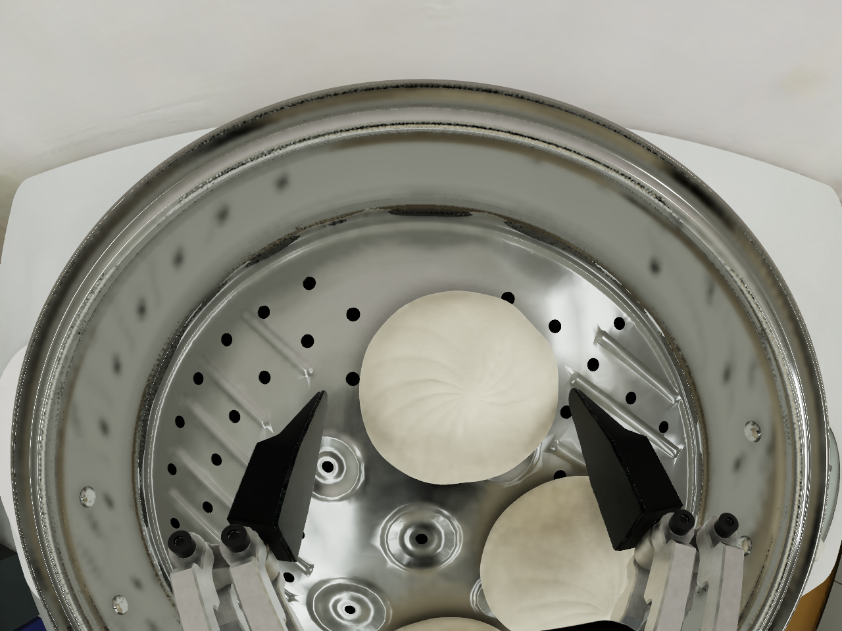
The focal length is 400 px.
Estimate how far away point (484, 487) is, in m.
0.151
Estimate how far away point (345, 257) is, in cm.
16.1
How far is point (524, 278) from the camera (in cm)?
16.1
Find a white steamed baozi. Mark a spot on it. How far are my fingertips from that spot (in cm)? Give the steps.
Where the fingertips would meet: pixel (450, 386), depth ≈ 14.0 cm
White steamed baozi: pixel (428, 366), depth ≈ 11.2 cm
Forward = object depth − fingertip depth = 11.2 − 14.0 = -2.8 cm
Right of the fingertips ≈ -0.8 cm
Down from the fingertips ≈ -1.1 cm
Distance = √(forward² + right² + down²) = √((-2.8)² + (-0.8)² + (-1.1)²) = 3.1 cm
